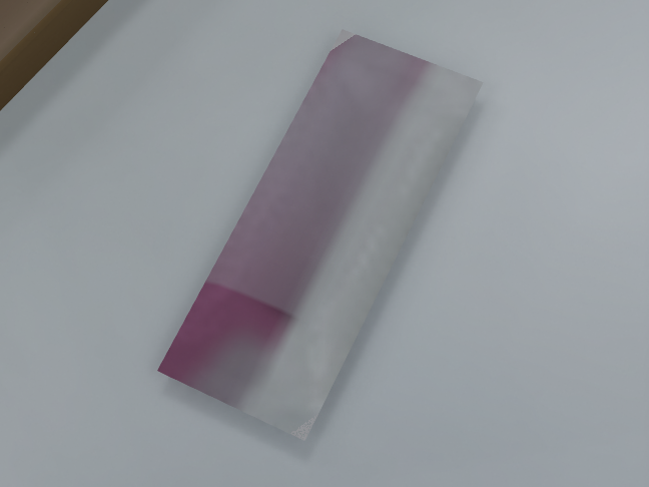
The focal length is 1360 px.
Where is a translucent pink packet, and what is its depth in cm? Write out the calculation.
Pixel: (283, 370)
Edges: (253, 193), (393, 263)
Size in the image = √((393 − 253)² + (263 − 193)²) = 157 px
True size ≈ 2.8 cm
Distance = focal length × true size / size in the image = 1360 × 2.8 / 157 = 24.3 cm
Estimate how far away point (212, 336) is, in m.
0.23
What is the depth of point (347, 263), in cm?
23.5
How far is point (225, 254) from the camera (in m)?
0.24
